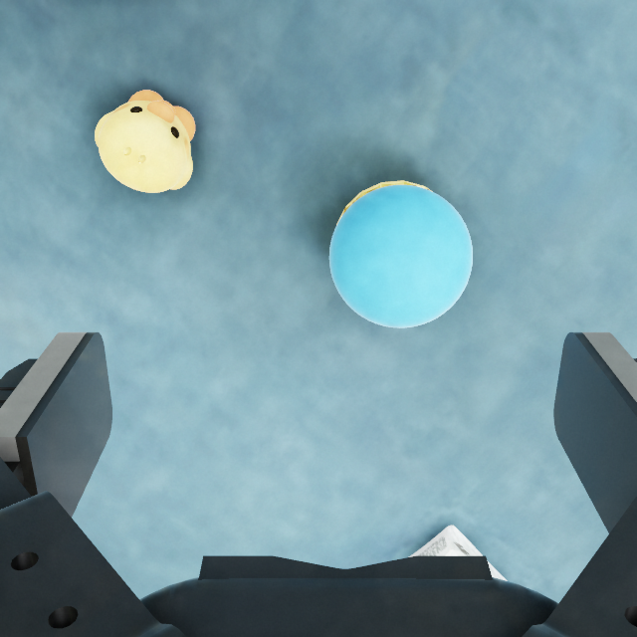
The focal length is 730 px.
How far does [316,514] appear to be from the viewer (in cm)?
34.7

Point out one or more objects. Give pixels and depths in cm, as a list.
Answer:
- duck [157,164]: 25.2 cm
- blue ball [415,259]: 23.5 cm

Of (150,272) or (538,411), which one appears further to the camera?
(538,411)

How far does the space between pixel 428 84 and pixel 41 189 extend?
0.500ft

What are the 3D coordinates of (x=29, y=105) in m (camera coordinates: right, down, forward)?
(-0.107, -0.079, 0.270)

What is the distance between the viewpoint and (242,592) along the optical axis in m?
0.074

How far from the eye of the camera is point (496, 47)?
261mm

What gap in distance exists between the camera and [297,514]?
34.7 cm

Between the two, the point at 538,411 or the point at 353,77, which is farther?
the point at 538,411

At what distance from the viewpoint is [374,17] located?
0.843ft

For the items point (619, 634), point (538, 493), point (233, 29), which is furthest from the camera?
point (538, 493)

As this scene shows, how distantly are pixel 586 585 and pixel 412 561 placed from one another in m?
0.019

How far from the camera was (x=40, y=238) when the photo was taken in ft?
0.954

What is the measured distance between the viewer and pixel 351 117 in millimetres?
271

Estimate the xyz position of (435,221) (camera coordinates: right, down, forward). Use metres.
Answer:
(0.038, -0.032, 0.238)

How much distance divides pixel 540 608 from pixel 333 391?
0.248m

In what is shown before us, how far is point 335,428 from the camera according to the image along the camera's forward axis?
32.7cm

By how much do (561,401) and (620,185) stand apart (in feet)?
0.572
